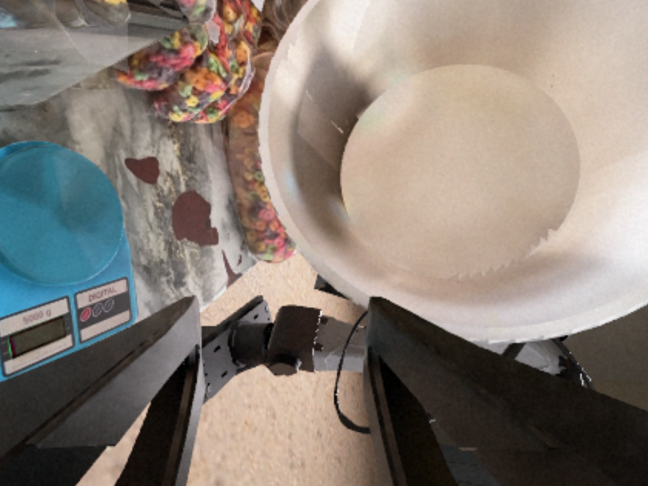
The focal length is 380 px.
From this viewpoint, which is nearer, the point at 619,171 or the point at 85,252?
the point at 619,171

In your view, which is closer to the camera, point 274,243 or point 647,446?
point 647,446

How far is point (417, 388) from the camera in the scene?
6.3cm

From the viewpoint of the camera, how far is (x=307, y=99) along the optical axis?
126 mm

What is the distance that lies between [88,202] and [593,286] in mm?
392

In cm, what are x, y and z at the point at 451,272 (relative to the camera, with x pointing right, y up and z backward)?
(4.9, -1.1, -16.1)

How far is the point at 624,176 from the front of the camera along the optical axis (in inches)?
4.85

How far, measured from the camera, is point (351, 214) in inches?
6.68

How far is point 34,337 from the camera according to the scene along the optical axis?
1.027 ft

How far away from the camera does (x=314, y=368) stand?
1.740 feet

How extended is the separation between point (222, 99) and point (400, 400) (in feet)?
1.842

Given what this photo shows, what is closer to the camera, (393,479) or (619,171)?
(393,479)

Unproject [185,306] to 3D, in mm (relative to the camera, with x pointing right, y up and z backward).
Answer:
(-30, -14, -79)

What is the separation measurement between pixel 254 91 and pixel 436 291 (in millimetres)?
561

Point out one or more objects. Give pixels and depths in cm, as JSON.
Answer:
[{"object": "blue kitchen scale", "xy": [31, 269], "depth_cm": 29.6}, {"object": "white plastic tub", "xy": [444, 56], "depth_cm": 15.5}]

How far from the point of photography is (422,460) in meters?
0.076

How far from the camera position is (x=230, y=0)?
1.679 ft

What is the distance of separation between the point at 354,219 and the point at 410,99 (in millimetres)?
56
